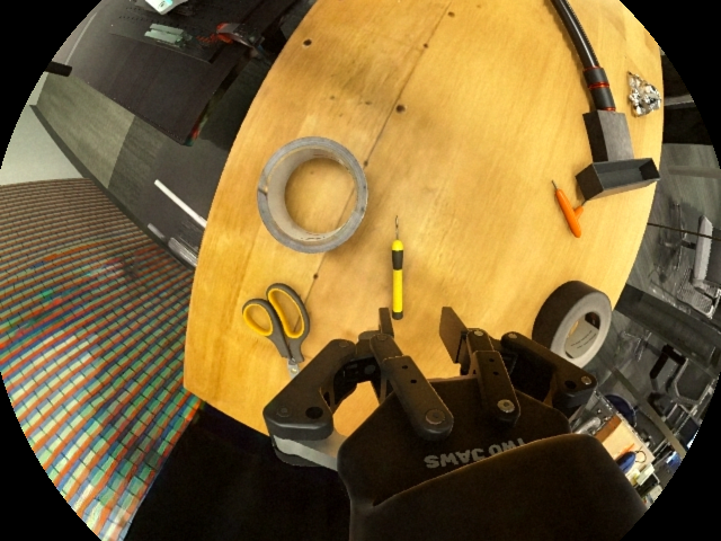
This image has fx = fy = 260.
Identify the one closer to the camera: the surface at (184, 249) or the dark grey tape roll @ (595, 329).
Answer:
dark grey tape roll @ (595, 329)
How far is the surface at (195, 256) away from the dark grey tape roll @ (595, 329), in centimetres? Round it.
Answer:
139
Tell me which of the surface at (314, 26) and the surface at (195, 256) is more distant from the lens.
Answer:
surface at (195, 256)
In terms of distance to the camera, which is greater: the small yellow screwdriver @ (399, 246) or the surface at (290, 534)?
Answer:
surface at (290, 534)
